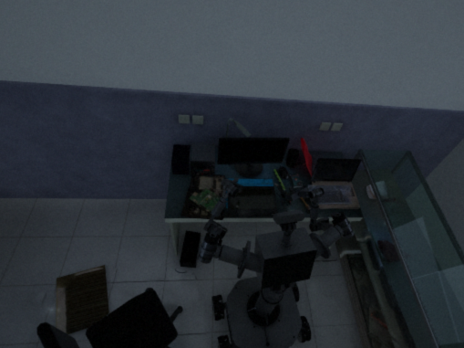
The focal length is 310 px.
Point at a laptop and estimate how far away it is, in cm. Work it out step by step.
Location: (341, 176)
Endpoints: (310, 183), (351, 184)
Size in the image = √((351 - 310)² + (184 - 183)²) = 41 px
Real size ≈ 34.6 cm
Distance = focal length × real size / size in the image = 310 × 34.6 / 41 = 261.6 cm
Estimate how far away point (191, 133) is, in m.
2.395
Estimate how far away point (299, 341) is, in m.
2.410
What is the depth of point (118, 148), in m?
2.448
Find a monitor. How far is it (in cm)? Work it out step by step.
Location: (264, 151)
Endpoints: (217, 158), (283, 158)
Size in the image = 283 - 217 = 66 px
Real size ≈ 50.6 cm
Distance = focal length × real size / size in the image = 310 × 50.6 / 66 = 237.7 cm
